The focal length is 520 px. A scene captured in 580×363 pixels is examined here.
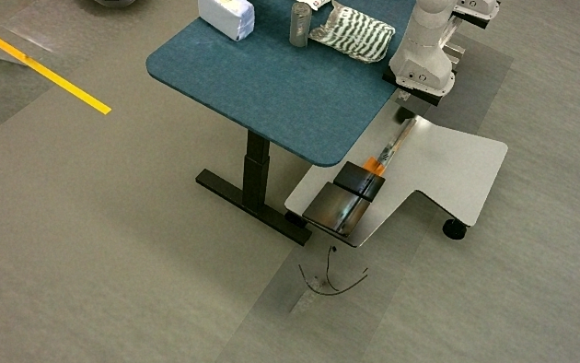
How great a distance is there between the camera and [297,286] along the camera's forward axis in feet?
6.730

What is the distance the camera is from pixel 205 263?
6.795ft

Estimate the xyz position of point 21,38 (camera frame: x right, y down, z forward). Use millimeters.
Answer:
(-1357, -724, 2694)

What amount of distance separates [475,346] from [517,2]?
2.464 m

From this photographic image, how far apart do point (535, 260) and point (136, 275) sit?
1685 mm

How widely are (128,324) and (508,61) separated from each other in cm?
252.2

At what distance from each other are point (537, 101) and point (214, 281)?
204.9 centimetres

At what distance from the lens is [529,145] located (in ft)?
8.702

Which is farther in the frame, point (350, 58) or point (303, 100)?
point (350, 58)

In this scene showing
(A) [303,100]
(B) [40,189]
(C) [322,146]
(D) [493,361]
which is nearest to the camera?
(C) [322,146]

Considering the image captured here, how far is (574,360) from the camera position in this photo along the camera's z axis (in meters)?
1.988

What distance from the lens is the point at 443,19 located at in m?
1.527

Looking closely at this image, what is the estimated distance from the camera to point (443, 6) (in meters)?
1.397

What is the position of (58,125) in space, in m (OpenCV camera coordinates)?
(-1.045, -0.251, 2.393)

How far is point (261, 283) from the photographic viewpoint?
2045 millimetres

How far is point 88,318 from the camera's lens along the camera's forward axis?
6.221ft

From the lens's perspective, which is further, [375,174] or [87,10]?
[87,10]
